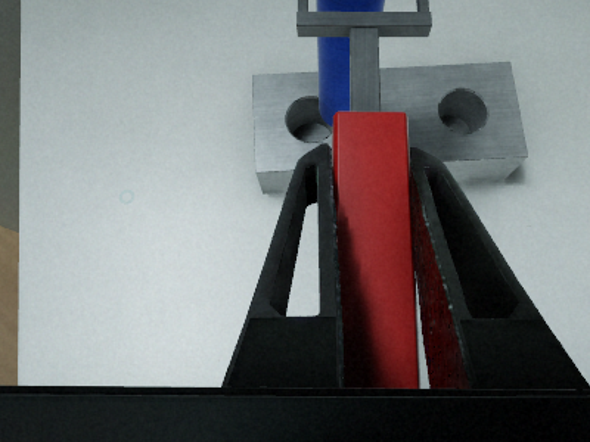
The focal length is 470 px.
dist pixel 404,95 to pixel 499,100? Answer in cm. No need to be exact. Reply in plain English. Going straight from pixel 404,95 to pixel 499,100 covers 5 cm.
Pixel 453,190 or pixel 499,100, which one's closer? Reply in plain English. Depth-wise, of pixel 499,100 and pixel 453,190, the nearer is pixel 453,190.
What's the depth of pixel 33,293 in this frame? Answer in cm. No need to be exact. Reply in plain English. Judging by eye, pixel 33,293 is 28 cm from the camera.
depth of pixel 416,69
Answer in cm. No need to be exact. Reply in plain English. In camera coordinates, pixel 416,69 has a depth of 27 cm.
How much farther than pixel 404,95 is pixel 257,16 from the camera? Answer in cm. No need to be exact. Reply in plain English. The depth of pixel 257,16 minus the depth of pixel 404,95 comes out to 6 cm.
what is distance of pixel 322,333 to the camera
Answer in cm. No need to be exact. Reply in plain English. Pixel 322,333 sits 7 cm from the camera.
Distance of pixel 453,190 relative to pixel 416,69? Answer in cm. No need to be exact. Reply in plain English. As the crow flies, pixel 416,69 to pixel 453,190 is 19 cm.
